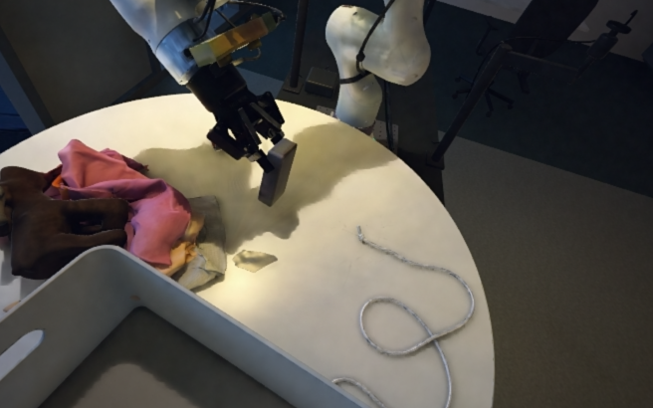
Q: Order the spot at pixel (480,258) and the brown plush animal at (26,210) by distance to the camera: which is closest?
A: the brown plush animal at (26,210)
Q: In this picture, how far from the camera is the dark grey eraser block at (283,156)? A rough figure will do.
A: approx. 48 cm
Q: Can you tell how far the spot at pixel (167,279) is from the camera? A rough figure will do.
A: approx. 32 cm
Q: Determine whether the spot at pixel (227,324) or the peach cloth at (188,241) is closer to the camera.
A: the spot at pixel (227,324)
